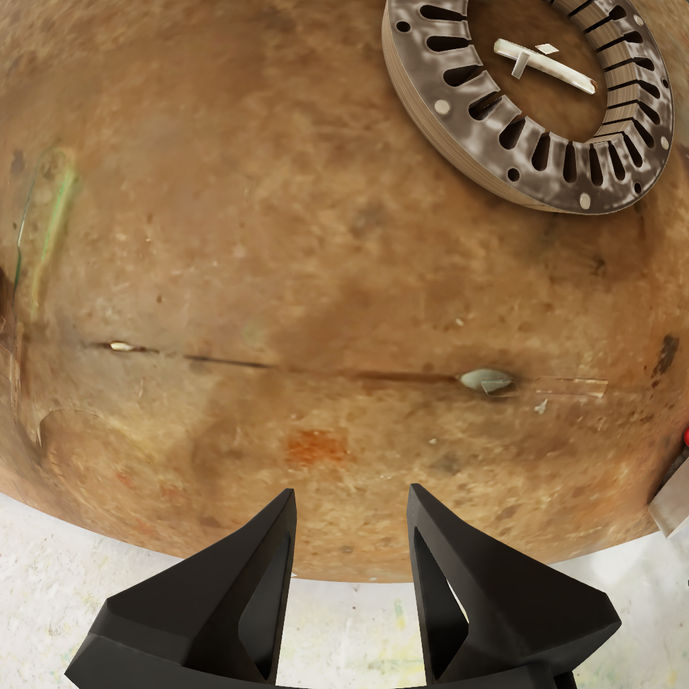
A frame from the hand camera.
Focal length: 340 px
### How far from the camera would you say the slotted metal ring at pixel (530, 160) is?
0.097 metres

### How far are the slotted metal ring at pixel (530, 160) and the slim white stick at pixel (506, 46) from each other?
0.056 metres

### What is the distance between the camera and point (518, 46)?
0.091 metres

